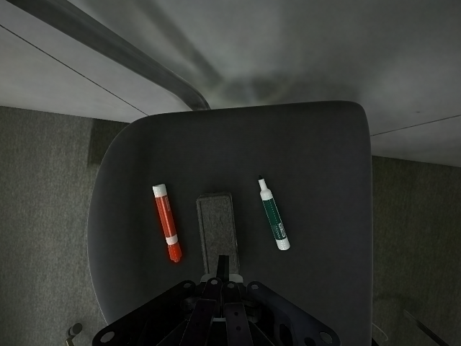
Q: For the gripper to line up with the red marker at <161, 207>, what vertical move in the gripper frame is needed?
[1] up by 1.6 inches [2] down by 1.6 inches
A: [1] up by 1.6 inches
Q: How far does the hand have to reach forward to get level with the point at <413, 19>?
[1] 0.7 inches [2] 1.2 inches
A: [1] 0.7 inches
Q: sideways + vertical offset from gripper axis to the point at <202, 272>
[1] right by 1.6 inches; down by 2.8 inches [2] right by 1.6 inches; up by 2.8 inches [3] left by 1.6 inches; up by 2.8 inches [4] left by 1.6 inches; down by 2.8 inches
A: [4] left by 1.6 inches; down by 2.8 inches
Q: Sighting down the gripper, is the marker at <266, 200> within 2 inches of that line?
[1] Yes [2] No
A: [2] No
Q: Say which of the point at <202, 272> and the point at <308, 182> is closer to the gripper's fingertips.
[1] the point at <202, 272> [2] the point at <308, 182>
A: [1] the point at <202, 272>
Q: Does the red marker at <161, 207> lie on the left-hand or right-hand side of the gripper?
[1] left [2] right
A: [1] left
